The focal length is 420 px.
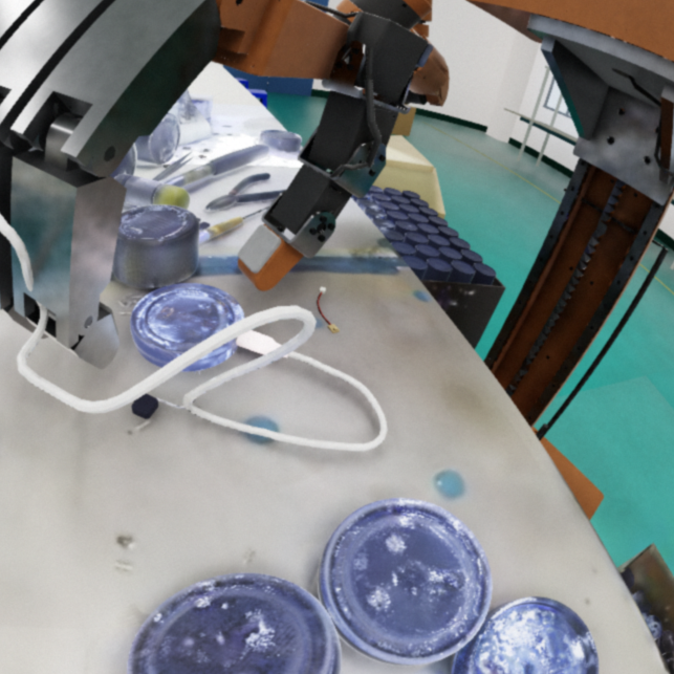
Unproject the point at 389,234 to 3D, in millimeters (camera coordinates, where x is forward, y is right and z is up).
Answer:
(1026, 133, 259)

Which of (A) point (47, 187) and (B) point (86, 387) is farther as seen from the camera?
(B) point (86, 387)

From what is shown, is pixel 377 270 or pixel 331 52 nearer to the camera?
pixel 331 52

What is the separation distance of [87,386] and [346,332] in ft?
0.505

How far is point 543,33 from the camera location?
0.869 feet

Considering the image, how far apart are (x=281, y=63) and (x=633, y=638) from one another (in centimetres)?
30.7

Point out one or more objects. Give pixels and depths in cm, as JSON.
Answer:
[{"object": "white cord", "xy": [55, 391], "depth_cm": 10.2}]

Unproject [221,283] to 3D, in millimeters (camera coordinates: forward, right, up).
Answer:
(273, -78, 36)

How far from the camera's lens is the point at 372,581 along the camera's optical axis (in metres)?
0.124

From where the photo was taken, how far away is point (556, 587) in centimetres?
14.9

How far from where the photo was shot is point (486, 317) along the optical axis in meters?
1.056

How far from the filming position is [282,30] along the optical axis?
130mm

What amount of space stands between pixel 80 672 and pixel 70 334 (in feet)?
0.391

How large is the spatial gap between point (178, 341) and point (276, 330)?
6.2cm

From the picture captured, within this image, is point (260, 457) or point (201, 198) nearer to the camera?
point (260, 457)

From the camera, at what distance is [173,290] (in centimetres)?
23.5

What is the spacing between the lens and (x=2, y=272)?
0.383 ft

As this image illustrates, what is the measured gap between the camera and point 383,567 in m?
0.128
